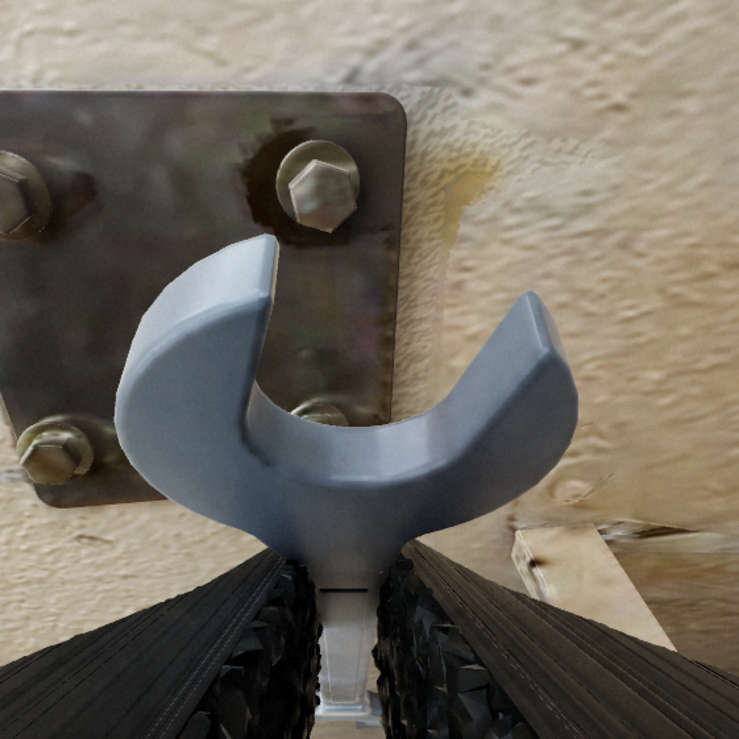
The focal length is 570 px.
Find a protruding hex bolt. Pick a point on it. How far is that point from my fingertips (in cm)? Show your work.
Where the fingertips would meet: at (347, 571), depth: about 8.6 cm
Protruding hex bolt: at (302, 182), depth: about 11.9 cm
Forward = object depth - fingertip depth = 11.9 - 8.6 = 3.3 cm
Right of the fingertips: about -0.9 cm
Down from the fingertips: about -6.9 cm
Straight-line distance = sqrt(forward^2 + right^2 + down^2) = sqrt(3.3^2 + (-0.9)^2 + (-6.9)^2) = 7.7 cm
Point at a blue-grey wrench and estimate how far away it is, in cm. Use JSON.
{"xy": [394, 482], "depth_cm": 4.7}
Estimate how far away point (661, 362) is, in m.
0.186
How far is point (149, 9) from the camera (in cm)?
12.6
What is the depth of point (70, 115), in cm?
12.7
